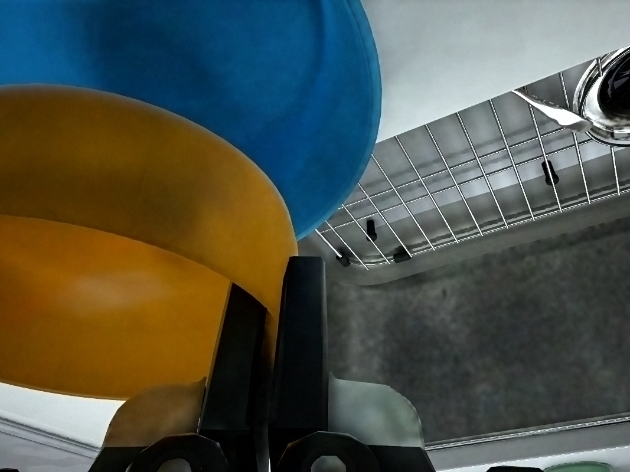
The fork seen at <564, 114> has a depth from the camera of 43.1 centimeters.
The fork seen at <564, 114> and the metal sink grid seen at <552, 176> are 9.4 centimeters apart.
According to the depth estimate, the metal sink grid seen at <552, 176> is 51.2 centimeters from the camera.
